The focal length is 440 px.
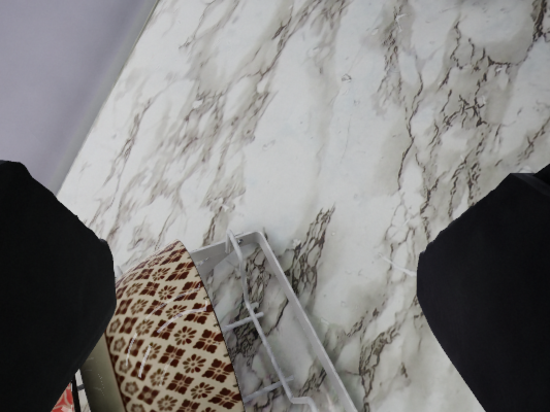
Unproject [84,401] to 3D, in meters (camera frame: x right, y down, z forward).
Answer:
(-0.166, 0.170, 0.381)

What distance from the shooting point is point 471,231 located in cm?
7.2

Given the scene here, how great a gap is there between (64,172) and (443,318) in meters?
0.549

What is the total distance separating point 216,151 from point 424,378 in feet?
0.795

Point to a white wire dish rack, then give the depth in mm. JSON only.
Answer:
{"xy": [209, 255], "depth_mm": 321}

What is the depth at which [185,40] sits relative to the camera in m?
0.461

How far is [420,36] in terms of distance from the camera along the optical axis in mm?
318

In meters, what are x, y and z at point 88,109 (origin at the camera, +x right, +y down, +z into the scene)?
(-0.230, -0.119, 0.538)

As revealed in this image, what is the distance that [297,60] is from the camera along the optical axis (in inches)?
14.63

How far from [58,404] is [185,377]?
48 mm

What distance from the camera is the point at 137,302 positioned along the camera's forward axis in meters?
0.195

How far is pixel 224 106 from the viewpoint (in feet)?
1.314

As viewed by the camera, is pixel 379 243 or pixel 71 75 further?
pixel 71 75

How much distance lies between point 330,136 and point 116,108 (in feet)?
0.906

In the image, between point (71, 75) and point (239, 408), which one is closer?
point (239, 408)

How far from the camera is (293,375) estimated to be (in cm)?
29.1

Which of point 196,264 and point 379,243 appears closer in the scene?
point 379,243

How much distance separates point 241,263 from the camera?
28.2 cm
